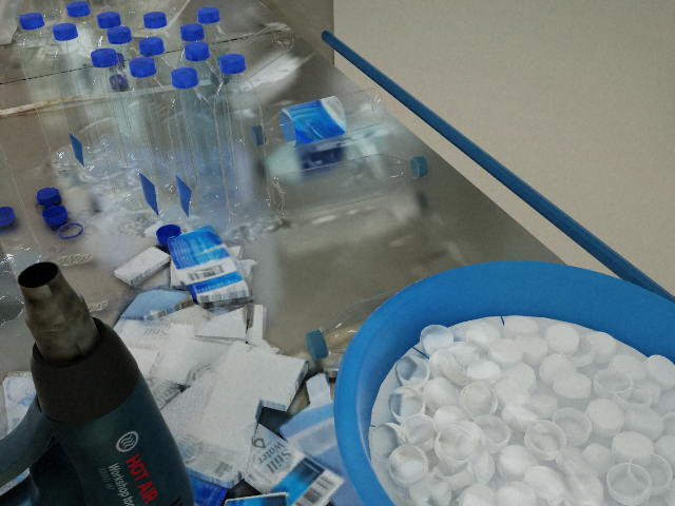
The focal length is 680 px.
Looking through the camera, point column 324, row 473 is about 22.5 inches away.
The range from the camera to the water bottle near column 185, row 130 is 29.1 inches.
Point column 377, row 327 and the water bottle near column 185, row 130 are 12.7 inches apart.
